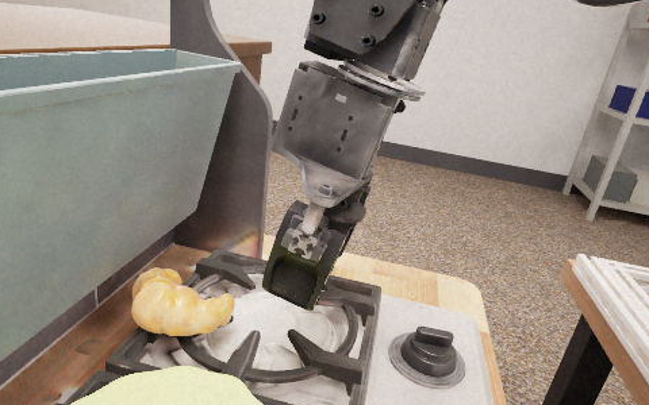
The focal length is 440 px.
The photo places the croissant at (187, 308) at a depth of 241 mm.
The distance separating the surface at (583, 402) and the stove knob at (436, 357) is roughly 348 mm.
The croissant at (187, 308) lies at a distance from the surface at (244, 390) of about 62 mm.
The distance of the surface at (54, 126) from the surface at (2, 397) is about 158 mm.
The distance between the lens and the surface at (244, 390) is 200 mm.
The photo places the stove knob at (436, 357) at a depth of 267 mm.
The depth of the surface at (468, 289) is 396 mm.
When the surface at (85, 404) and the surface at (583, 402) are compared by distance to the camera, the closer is the surface at (85, 404).
